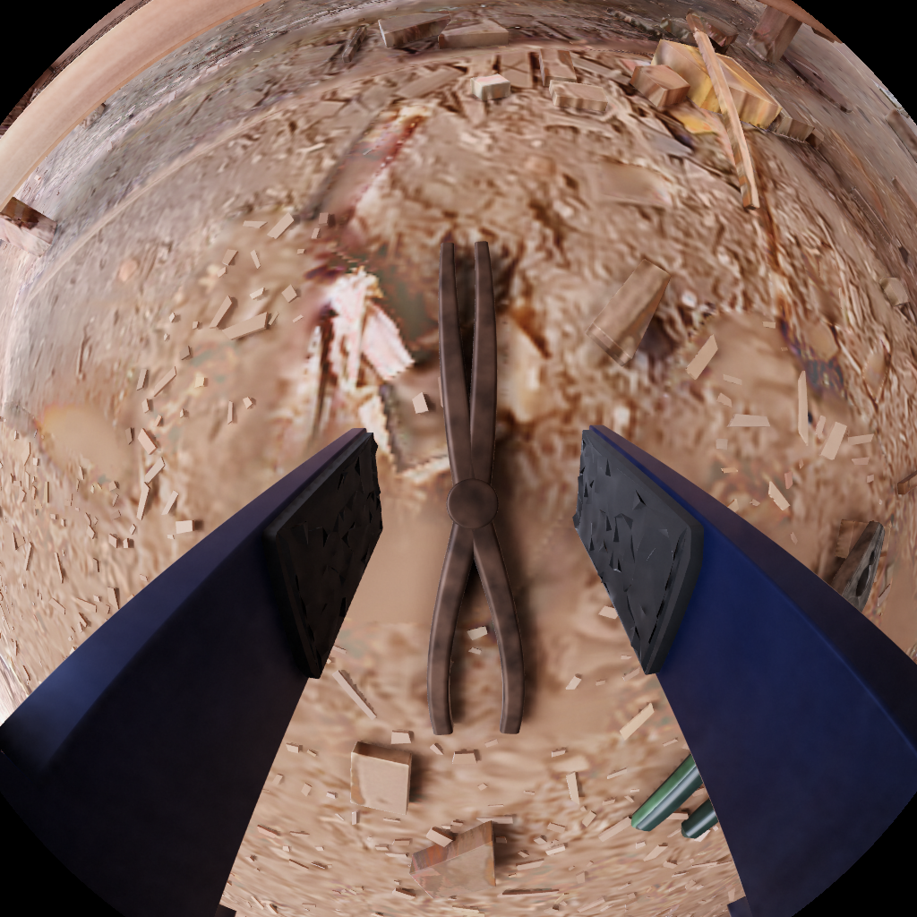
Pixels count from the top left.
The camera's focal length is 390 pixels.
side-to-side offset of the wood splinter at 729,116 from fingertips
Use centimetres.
right by 13.4 centimetres
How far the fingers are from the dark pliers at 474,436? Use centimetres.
2.9 centimetres
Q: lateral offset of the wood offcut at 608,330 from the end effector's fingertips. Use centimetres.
right by 4.4 centimetres
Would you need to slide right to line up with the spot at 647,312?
yep
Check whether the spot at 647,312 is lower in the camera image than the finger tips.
nope
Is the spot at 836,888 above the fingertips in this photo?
nope
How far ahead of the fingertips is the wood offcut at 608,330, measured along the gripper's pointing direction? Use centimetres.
4.0 centimetres
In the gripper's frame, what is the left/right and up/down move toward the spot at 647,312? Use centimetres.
right by 5.9 centimetres and up by 4.5 centimetres
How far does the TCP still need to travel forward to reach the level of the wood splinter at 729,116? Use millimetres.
77 millimetres
